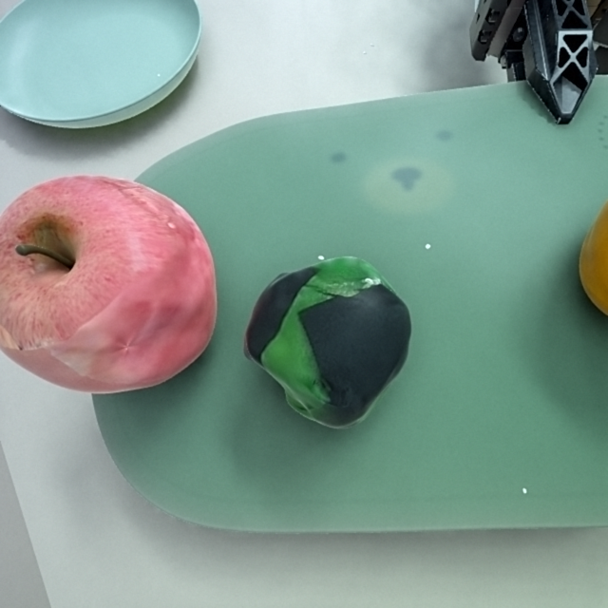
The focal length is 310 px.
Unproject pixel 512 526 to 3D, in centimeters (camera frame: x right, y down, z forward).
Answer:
(7.7, 8.2, 11.2)

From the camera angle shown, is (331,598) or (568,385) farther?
(331,598)

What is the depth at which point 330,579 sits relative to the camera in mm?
155

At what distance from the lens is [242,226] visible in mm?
156

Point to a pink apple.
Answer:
(108,243)

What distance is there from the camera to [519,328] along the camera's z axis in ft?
0.42

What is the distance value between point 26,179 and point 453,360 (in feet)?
1.09

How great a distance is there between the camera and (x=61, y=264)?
0.09 metres

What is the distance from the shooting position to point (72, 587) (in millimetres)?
159

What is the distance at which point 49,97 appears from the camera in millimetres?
268

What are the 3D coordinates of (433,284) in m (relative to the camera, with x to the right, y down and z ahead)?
(0.057, -0.009, 0.135)

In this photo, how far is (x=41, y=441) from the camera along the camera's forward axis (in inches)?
7.19

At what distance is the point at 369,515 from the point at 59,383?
11.7 cm

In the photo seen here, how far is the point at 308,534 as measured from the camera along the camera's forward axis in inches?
6.37

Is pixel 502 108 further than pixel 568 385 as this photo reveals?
Yes

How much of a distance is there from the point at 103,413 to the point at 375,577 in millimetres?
156

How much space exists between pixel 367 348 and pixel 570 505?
10.5 centimetres

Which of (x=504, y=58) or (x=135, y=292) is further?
(x=504, y=58)
